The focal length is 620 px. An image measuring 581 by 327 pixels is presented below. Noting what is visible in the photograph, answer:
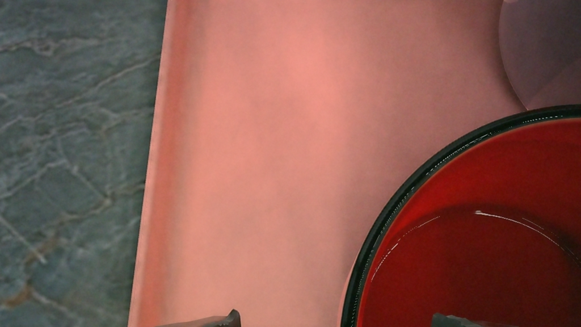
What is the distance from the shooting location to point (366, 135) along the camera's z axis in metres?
0.198

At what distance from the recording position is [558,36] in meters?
0.155

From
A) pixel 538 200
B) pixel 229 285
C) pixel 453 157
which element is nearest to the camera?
pixel 453 157

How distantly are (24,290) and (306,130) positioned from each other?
0.104 meters

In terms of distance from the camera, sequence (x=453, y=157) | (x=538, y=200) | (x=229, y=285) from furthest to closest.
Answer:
(x=229, y=285) > (x=538, y=200) > (x=453, y=157)

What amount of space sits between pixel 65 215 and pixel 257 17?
0.091 metres

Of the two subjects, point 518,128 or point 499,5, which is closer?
point 518,128

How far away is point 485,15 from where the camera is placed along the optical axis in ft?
0.674

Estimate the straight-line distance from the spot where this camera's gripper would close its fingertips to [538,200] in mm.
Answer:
96

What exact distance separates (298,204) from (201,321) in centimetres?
11.4

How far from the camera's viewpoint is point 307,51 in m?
0.205

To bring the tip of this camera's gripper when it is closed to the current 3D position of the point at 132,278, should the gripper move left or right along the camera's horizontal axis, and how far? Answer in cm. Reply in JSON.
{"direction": "left", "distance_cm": 5.6}

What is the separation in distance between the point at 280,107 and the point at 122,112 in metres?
0.054

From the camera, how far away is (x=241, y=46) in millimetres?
207

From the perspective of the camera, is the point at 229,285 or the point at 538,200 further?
the point at 229,285

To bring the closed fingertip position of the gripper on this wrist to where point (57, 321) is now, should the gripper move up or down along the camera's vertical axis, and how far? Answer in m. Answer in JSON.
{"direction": "down", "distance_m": 0.028}

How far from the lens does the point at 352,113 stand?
0.200 m

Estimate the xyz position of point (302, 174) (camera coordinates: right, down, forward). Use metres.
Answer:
(0.004, 0.003, 0.196)

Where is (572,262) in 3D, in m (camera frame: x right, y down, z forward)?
(0.083, 0.029, 0.181)

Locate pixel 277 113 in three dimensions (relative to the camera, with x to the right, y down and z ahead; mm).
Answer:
(-4, -16, 201)

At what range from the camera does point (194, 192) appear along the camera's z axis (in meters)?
0.196

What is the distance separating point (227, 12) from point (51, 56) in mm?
63

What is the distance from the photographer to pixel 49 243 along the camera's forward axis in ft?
0.653

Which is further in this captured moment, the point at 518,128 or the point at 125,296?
the point at 125,296

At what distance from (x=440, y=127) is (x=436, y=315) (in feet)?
0.366

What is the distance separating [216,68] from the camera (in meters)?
0.205

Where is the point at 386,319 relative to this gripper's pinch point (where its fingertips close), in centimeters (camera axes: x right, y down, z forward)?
(2.2, 2.4, 8.5)
